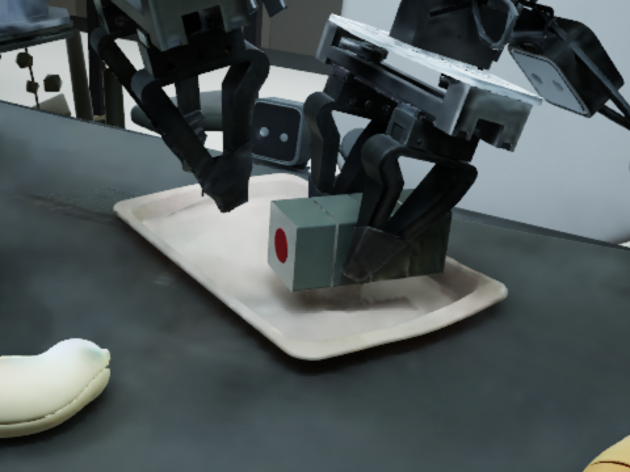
dist the banana at <53, 387> to point <297, 260>?
A. 6.8 centimetres B. 62.0 centimetres C. 29.6 centimetres D. 14.1 centimetres

D

How far would I have to move to get from point <12, 412> to point <109, 241> in a straight line?
A. 4.4 centimetres B. 9.4 centimetres C. 20.4 centimetres D. 2.0 centimetres

C

Checking: how far is point <334, 350> from my camera right now?
A. 24.8 centimetres B. 8.8 centimetres C. 14.8 centimetres D. 41.5 centimetres

D

Guess how far the banana at <53, 387> is from the lens.
A. 34.9 centimetres B. 83.5 centimetres C. 22.6 centimetres D. 54.0 centimetres

A

Is point <456, 165> in front of point <277, 105>, as seen from the camera?
A. No B. Yes

B

Need the closer of point <109, 241> and point <297, 260> to the camera.
A. point <109, 241> B. point <297, 260>

B

which is nearer, point <12, 412> or point <137, 265>
A. point <12, 412> B. point <137, 265>

A

I want to know how far point <277, 105> is from point <456, 165>.
A. 12.2 centimetres B. 26.5 centimetres

B

